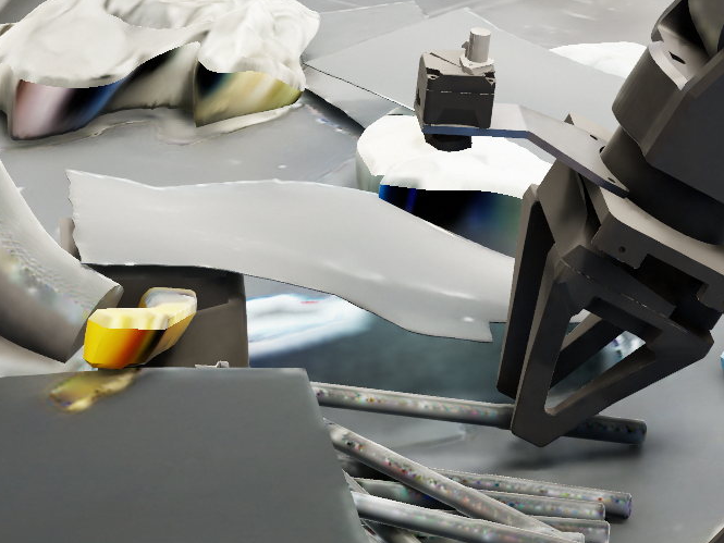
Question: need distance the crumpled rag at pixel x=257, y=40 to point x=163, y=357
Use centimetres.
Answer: 32 centimeters

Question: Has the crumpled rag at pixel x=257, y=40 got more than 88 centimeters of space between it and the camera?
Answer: yes

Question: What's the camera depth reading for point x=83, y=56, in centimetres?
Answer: 198 centimeters

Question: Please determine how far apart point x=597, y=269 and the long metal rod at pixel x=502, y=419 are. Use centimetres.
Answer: 9 centimeters

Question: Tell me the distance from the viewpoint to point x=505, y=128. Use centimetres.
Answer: 162 centimeters

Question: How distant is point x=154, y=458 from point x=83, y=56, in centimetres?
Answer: 41 centimeters

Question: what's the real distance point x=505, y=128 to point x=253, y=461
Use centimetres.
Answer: 15 centimeters

